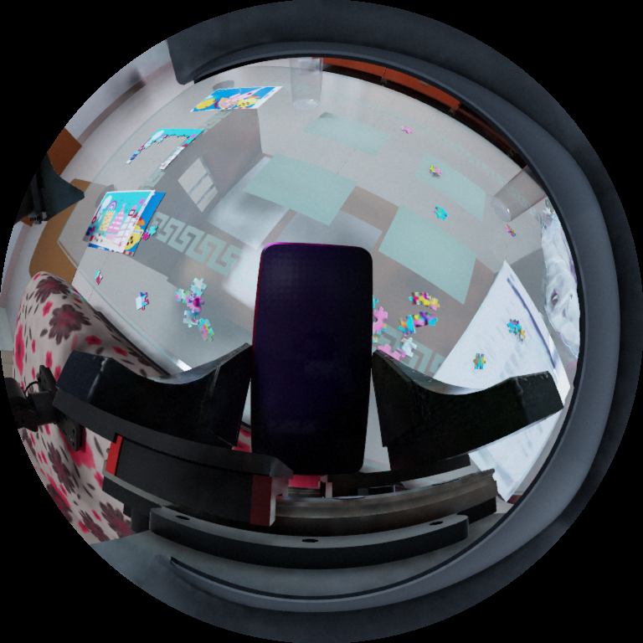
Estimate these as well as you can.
1. When you look at this picture and think about how far things are from the camera, which would you say is nearer, the blue picture card at x=244, y=93 or the seaside scene picture card at x=101, y=228?
the seaside scene picture card
2. If you measured straight from the blue picture card at x=244, y=93 to the black phone at x=298, y=291 with a ruler, what would you get?
48.3 cm
3. How far is the seaside scene picture card at x=101, y=228 away from the clear jar at x=304, y=71?
40.0 cm
4. Depth of the clear jar at x=304, y=71 minus depth of the black phone at x=298, y=291?
2.7 cm
5. Depth estimate for the spot at x=326, y=421, please.
13.9 cm
